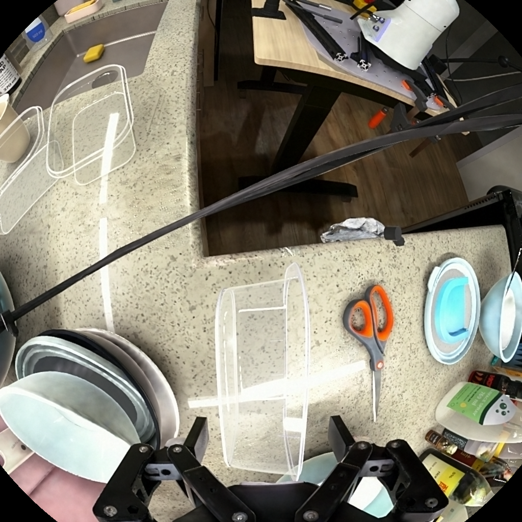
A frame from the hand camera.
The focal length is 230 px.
the clear tub @ (76, 142) separation from fingertips	0.423 meters
the orange handled scissors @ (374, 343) distance (gripper tips)	0.179 meters
the lid @ (472, 306) range from camera	0.309 meters
